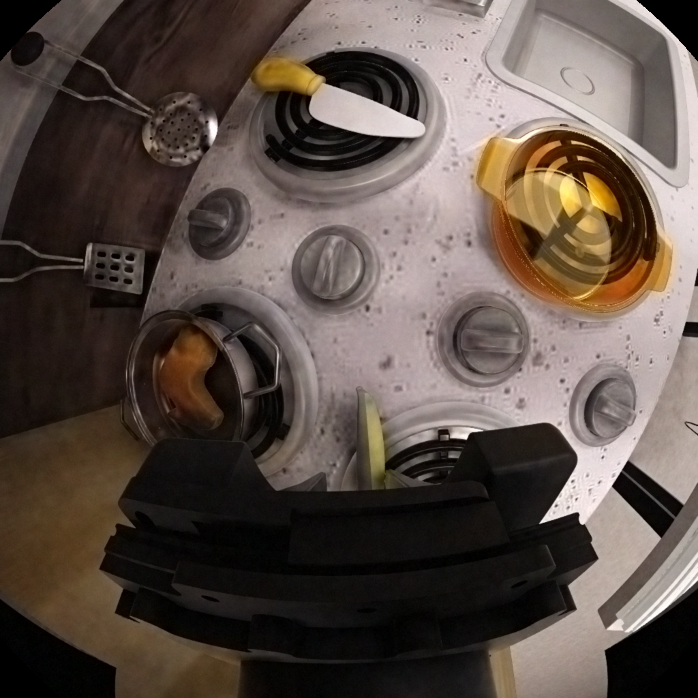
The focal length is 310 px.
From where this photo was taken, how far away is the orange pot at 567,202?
125 mm
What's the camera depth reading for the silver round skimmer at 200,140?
162 mm
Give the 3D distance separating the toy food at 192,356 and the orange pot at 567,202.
225 mm
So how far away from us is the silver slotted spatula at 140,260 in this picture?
169 mm
